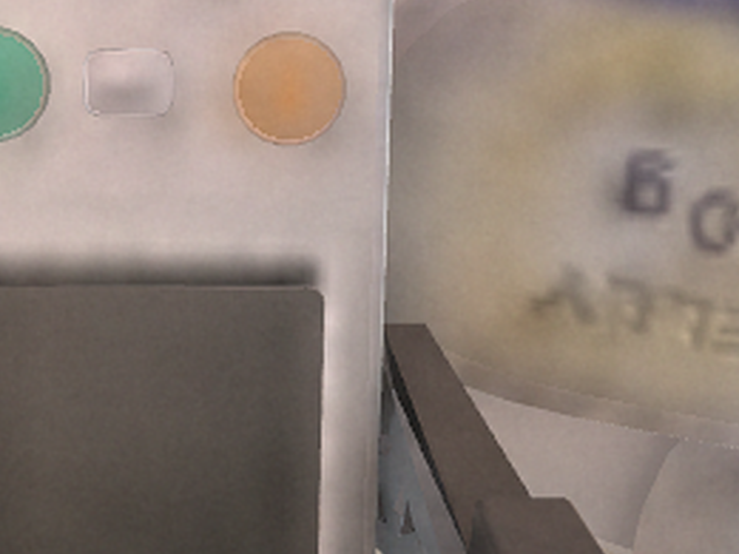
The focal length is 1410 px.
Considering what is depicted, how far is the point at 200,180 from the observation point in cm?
12.4

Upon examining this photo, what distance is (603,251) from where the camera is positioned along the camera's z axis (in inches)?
7.97

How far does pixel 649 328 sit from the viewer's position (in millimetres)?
206

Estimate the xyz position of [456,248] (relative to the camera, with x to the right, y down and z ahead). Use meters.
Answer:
(0.011, -0.004, 0.196)

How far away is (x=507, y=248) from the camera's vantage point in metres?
0.198

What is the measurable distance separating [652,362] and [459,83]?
50 millimetres

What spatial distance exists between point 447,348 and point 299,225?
0.075 m

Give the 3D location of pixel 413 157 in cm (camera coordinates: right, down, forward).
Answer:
(0.6, -1.6, 19.0)

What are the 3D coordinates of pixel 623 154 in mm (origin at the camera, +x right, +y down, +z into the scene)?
(34, -17, 198)

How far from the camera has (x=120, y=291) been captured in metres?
0.125

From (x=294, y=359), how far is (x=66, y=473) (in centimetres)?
2.3

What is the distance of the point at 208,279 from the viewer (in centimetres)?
12.6

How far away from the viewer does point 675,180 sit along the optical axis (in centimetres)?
20.1

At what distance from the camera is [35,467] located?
127 mm

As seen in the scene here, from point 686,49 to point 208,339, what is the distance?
93 mm

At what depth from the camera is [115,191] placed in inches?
4.85
